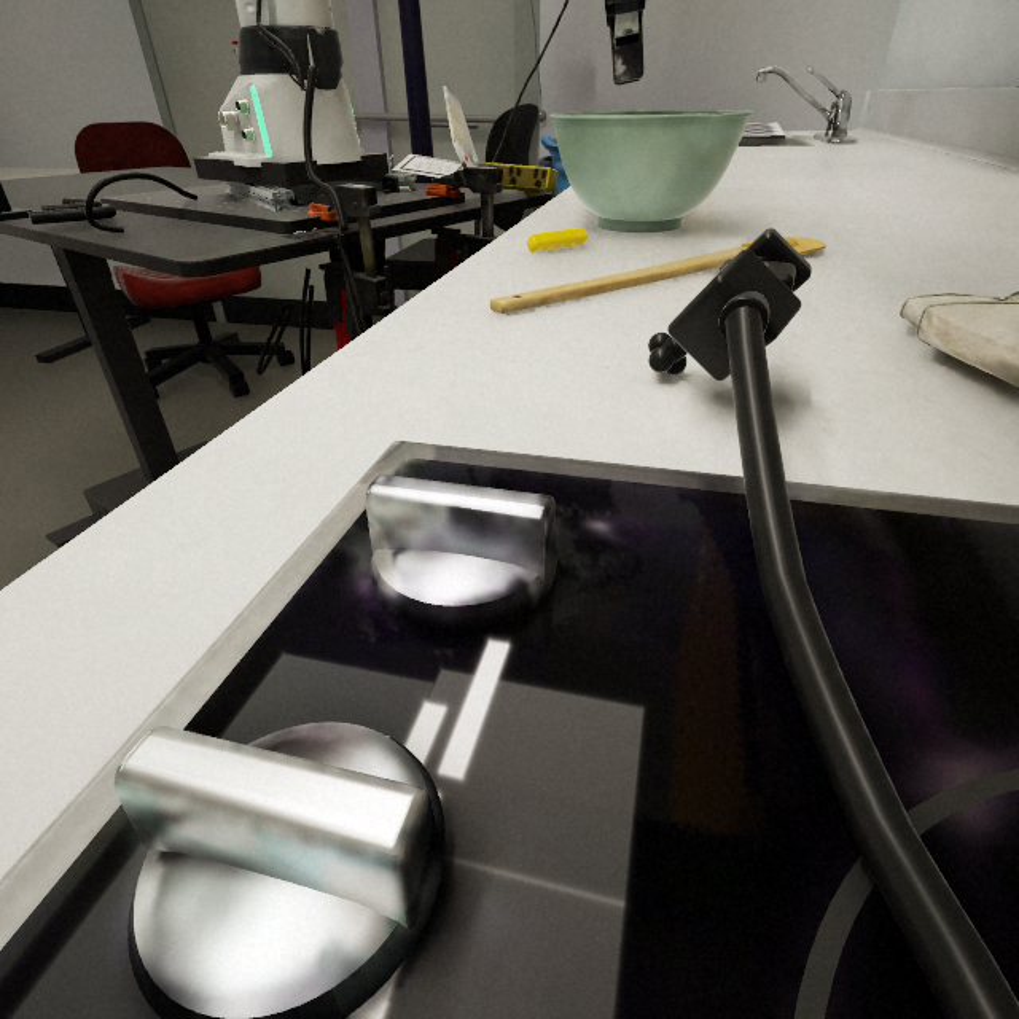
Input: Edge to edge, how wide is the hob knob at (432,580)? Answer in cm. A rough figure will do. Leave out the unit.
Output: 4
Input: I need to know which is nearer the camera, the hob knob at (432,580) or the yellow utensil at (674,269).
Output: hob knob
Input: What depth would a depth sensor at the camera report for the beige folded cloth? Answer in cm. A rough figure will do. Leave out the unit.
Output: 25
